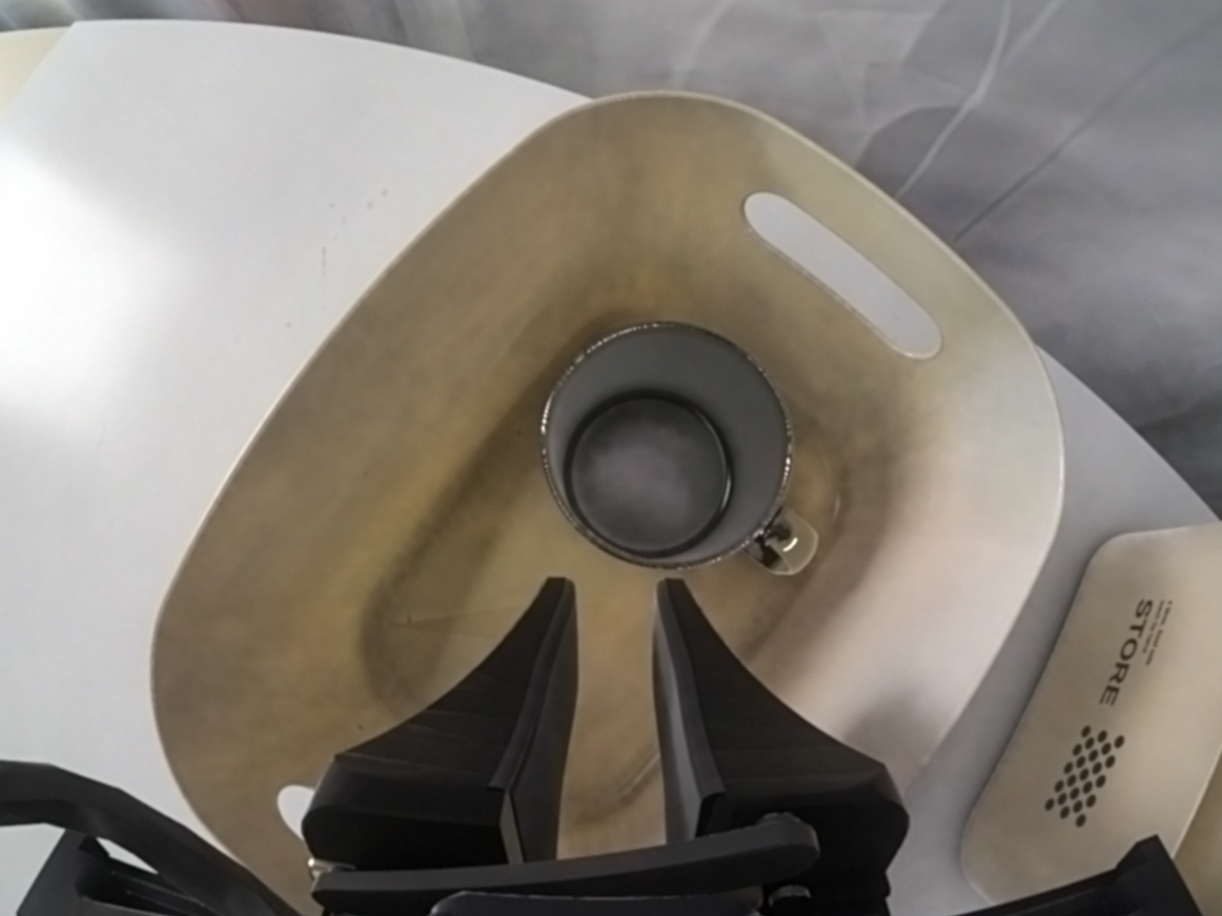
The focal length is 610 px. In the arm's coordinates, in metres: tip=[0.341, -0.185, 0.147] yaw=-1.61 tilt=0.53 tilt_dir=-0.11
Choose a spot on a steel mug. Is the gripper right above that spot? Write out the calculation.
Steel mug: pixel (629, 453)
Going straight down, the gripper lands at: (603, 586)
Error right in the picture ≈ 0.011 m
Error up in the picture ≈ 0.059 m
Picture right, in the arm's axes = (cos(yaw), sin(yaw)) = (cos(-1.61), sin(-1.61)) = (-0.039, -0.999)
Picture up, in the arm's axes = (-sin(yaw), cos(yaw)) = (0.999, -0.039)
Move = error right · picture right + error up · picture up = 0.011 · (-0.039, -0.999) + 0.059 · (0.999, -0.039) = (0.059, -0.013) m
Target = tip + move = (0.341, -0.185) + (0.059, -0.013) = (0.400, -0.198) m
Length of the move = √(0.059² + (-0.013)²) = 0.060 m
Lined up (within 0.02 m)? 0.060 ≥ 0.02, so no
